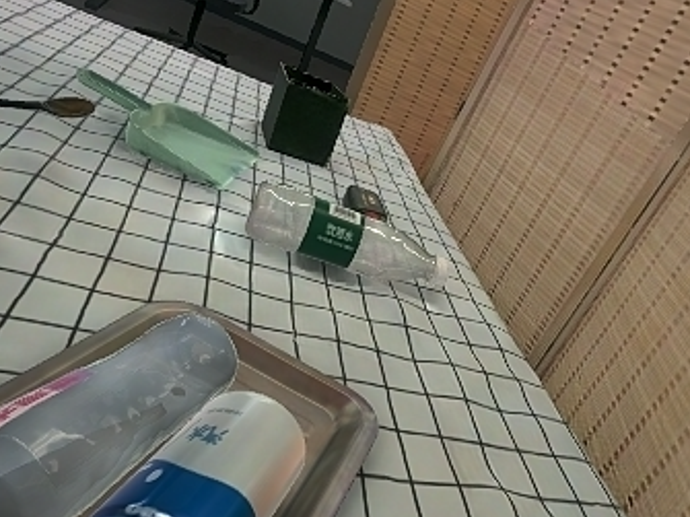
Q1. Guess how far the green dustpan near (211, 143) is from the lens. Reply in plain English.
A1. From where the picture was taken, the green dustpan near (211, 143) is about 77.3 centimetres away.

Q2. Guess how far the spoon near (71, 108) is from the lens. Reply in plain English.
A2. From where the picture was taken, the spoon near (71, 108) is about 55.5 centimetres away.

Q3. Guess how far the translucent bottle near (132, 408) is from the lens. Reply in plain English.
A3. From where the picture was taken, the translucent bottle near (132, 408) is about 30.3 centimetres away.

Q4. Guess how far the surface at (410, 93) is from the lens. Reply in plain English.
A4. From where the picture was taken, the surface at (410, 93) is about 152.1 centimetres away.

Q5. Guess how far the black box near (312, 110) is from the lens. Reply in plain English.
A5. From where the picture was taken, the black box near (312, 110) is about 82.5 centimetres away.

